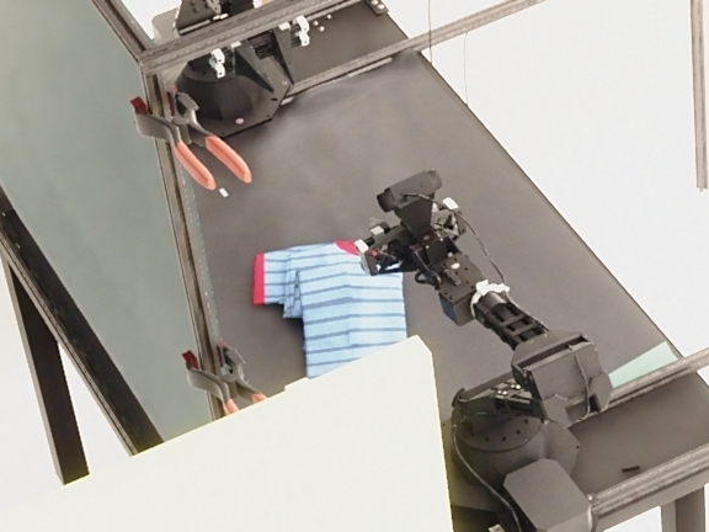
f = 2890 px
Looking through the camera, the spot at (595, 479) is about 3.96 m away.
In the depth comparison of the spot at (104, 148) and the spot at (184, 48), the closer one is the spot at (184, 48).
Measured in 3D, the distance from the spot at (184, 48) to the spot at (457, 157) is 1.43 m.
